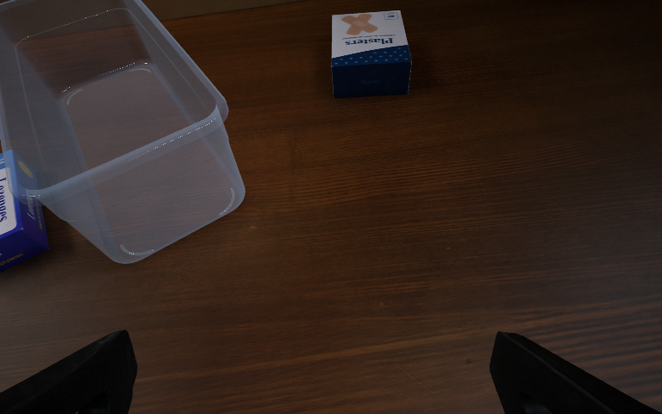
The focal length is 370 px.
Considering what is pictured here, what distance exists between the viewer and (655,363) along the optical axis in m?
0.22

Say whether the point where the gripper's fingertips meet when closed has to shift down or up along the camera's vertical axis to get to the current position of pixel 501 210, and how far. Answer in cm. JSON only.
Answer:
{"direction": "up", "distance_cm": 3.6}

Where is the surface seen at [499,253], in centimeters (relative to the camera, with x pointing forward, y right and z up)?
(27.2, 12.2, -3.3)

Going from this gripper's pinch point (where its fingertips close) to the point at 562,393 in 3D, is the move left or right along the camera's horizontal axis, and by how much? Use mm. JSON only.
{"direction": "right", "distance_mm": 50}

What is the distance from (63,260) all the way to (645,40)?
623 mm

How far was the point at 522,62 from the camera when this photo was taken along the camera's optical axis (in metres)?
0.41

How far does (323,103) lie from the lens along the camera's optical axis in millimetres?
395

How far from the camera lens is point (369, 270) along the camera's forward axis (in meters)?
0.27

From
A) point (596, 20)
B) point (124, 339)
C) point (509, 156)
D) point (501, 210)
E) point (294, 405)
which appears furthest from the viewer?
point (596, 20)

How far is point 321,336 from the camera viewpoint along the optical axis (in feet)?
0.80

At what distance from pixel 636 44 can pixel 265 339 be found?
0.50m

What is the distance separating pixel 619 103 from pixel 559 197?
147 mm

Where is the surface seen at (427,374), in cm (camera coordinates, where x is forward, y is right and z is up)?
(22.5, 5.8, -10.1)

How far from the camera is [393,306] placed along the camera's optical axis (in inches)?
9.96

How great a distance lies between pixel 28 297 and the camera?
0.915ft

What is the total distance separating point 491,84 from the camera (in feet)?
1.29

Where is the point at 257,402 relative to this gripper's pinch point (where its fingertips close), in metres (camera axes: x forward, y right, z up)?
(0.122, -0.040, -0.077)

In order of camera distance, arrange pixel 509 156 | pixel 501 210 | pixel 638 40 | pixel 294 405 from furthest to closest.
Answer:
pixel 638 40 → pixel 509 156 → pixel 501 210 → pixel 294 405

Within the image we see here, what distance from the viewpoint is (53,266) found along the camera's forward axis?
29.4 cm

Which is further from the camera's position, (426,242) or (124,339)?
(426,242)

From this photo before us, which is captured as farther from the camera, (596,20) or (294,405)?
(596,20)

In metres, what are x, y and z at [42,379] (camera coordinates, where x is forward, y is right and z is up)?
(0.073, -0.056, -0.034)

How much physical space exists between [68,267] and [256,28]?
37.8 cm

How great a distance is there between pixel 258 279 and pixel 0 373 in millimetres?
175

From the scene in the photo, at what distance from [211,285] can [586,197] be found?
0.30m

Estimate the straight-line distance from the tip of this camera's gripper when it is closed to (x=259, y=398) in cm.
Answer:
14.9
